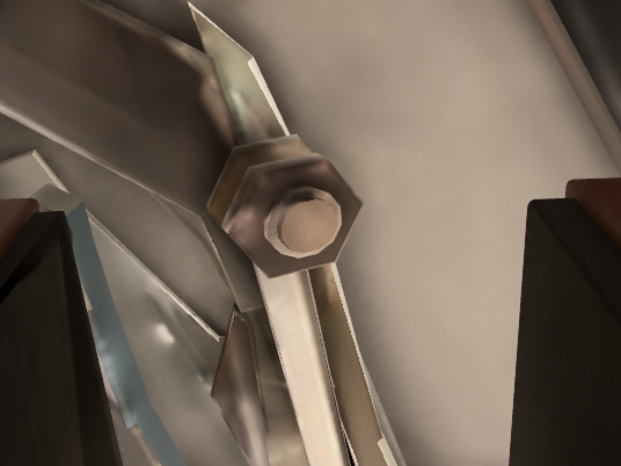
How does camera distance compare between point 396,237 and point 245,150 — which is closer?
point 245,150

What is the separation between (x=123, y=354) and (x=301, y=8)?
0.056 metres

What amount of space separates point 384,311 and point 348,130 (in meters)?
0.031

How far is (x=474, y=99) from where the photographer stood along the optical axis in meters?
0.131

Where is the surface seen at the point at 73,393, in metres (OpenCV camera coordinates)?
(-0.016, 0.011, 0.060)

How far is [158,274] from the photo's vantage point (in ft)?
0.459

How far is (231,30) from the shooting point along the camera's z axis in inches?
4.98

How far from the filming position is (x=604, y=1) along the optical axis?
113 millimetres

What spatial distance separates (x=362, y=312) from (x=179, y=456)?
37mm

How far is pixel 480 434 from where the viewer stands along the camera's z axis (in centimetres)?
15.3

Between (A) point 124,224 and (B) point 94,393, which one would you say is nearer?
(B) point 94,393

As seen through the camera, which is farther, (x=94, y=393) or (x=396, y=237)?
(x=396, y=237)

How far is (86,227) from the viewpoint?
118 millimetres

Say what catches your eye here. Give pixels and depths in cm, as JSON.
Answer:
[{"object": "bolt", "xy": [294, 195], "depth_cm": 10.1}, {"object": "shiny metal strip", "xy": [319, 408], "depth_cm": 13.0}]

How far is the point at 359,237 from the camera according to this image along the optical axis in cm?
13.9

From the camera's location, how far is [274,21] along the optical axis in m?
0.126

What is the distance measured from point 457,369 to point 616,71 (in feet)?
0.186

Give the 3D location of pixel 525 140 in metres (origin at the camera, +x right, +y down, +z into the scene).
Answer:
(0.033, -0.014, 0.134)
